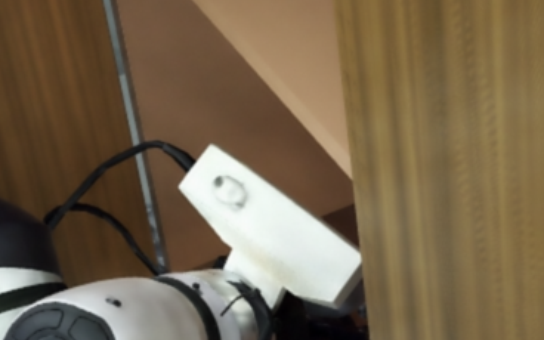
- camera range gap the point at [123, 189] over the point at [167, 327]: 0.4 m
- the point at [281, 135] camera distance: 1.5 m
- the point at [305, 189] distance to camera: 1.5 m
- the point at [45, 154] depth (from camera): 1.4 m
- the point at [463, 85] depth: 0.7 m
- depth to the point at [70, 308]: 1.0 m
